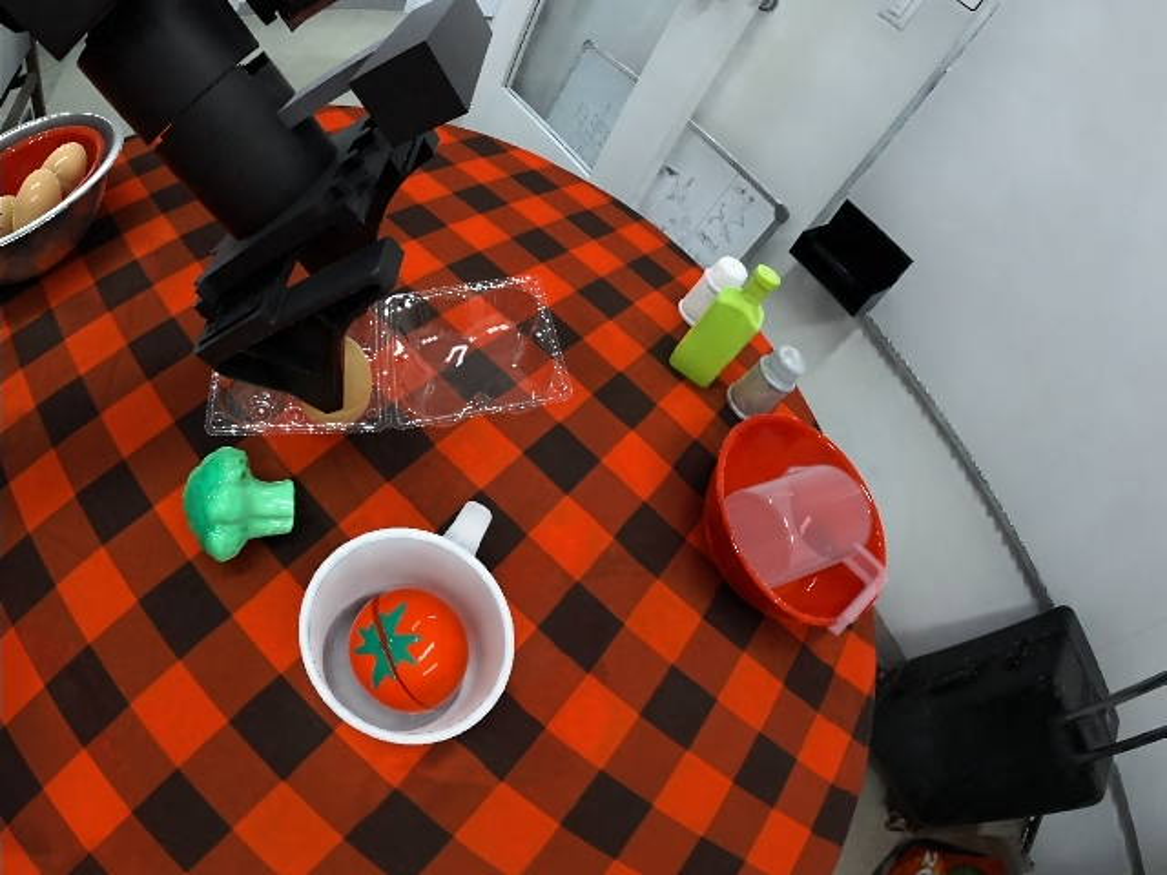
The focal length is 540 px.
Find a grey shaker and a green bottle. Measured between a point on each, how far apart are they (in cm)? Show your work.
Grey shaker: pixel (777, 380), depth ≈ 41.8 cm
Green bottle: pixel (717, 352), depth ≈ 42.4 cm
Offset across the image ≈ 5.4 cm
Depth offset = 42.4 - 41.8 = 0.6 cm
Total distance = √(offset across the image² + depth offset²) = √(5.4² + 0.6²) = 5.4 cm
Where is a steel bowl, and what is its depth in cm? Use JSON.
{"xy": [66, 225], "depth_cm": 23.6}
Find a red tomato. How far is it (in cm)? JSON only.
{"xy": [367, 658], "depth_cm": 21.5}
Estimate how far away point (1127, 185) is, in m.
0.531
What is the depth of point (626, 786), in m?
0.262
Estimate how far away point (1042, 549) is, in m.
0.870
